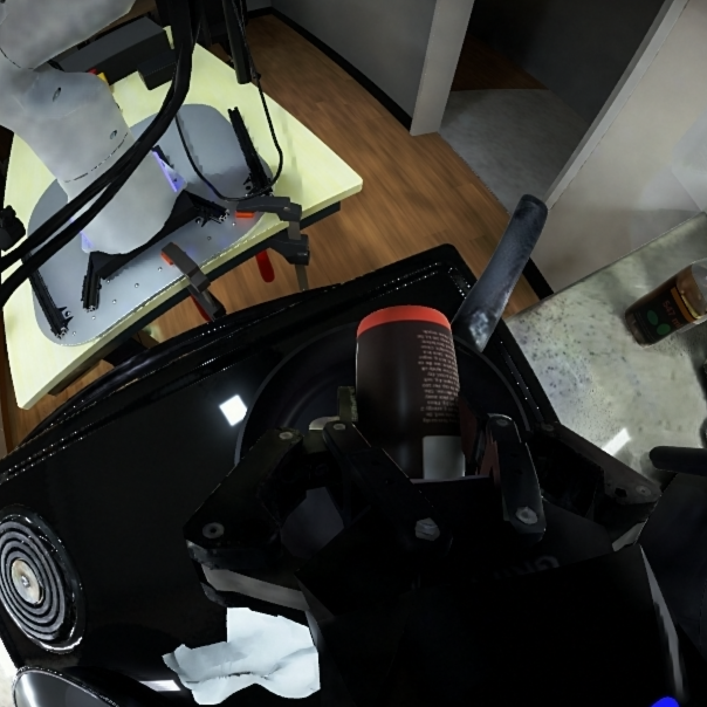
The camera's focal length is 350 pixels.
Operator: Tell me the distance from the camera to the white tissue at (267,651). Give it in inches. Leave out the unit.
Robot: 8.7
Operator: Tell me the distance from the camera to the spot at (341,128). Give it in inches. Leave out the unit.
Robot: 66.4
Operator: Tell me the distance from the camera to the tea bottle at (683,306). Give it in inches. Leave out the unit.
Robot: 11.7
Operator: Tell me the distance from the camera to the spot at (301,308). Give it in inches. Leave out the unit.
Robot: 12.8
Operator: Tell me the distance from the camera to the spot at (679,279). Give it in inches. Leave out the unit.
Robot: 11.6
